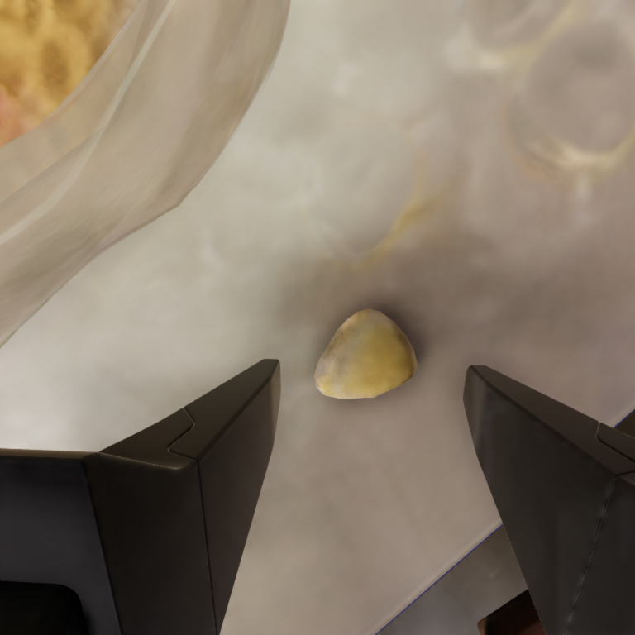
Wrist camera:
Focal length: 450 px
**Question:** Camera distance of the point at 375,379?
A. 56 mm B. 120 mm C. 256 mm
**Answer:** B

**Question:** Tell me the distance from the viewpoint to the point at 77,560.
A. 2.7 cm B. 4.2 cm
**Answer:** B

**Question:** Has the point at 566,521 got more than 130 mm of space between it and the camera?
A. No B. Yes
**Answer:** A

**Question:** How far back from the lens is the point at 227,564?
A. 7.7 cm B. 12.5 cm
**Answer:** A

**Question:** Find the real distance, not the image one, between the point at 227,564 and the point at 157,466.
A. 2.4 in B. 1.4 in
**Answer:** B

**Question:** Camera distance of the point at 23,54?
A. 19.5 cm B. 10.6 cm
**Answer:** B

